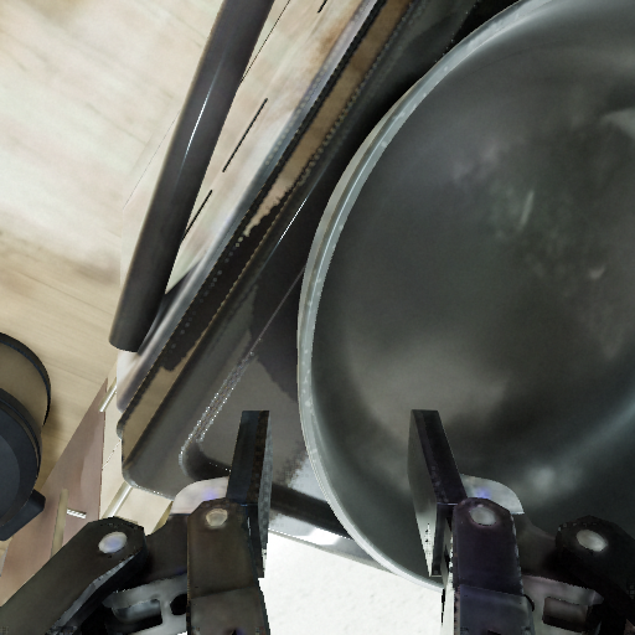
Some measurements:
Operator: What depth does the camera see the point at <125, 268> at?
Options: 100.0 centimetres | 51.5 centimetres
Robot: 51.5 centimetres
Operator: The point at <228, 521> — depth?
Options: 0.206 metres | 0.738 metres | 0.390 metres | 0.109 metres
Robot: 0.109 metres
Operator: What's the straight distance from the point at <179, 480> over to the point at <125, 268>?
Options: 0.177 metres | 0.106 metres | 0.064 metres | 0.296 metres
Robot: 0.296 metres
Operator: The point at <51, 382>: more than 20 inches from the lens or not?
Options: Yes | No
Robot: Yes
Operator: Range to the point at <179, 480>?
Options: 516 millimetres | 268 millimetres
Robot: 268 millimetres
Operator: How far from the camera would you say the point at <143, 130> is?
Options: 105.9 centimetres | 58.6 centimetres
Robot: 105.9 centimetres
